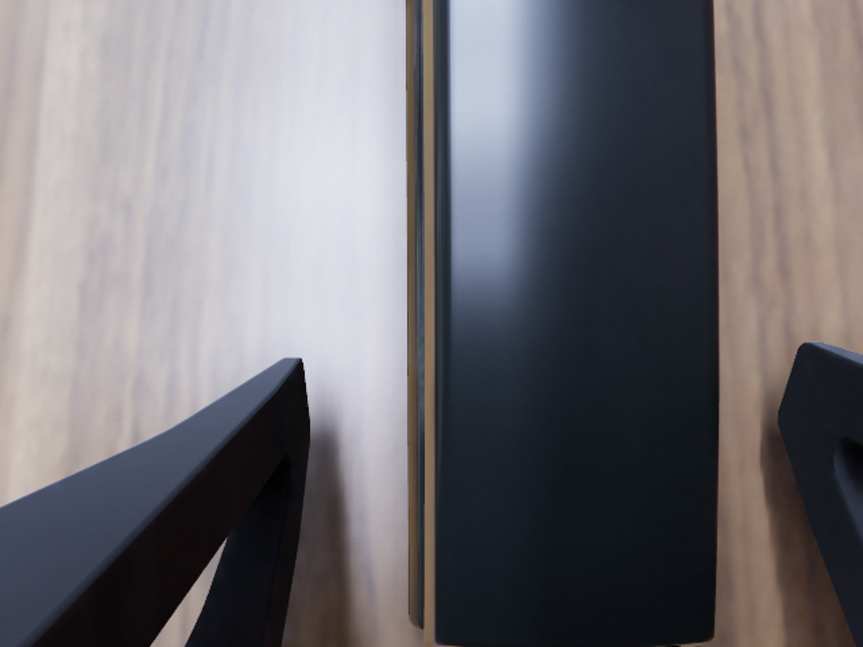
The spot at pixel 738,417 lies roughly 3.7 centimetres from the fingertips.
With respect to the gripper tips, the lateral displacement of the spot at pixel 355,82 is 3.0 centimetres to the left.
Getting the TCP in line with the spot at pixel 184,100 takes 6.0 centimetres to the left and 3.0 centimetres up.
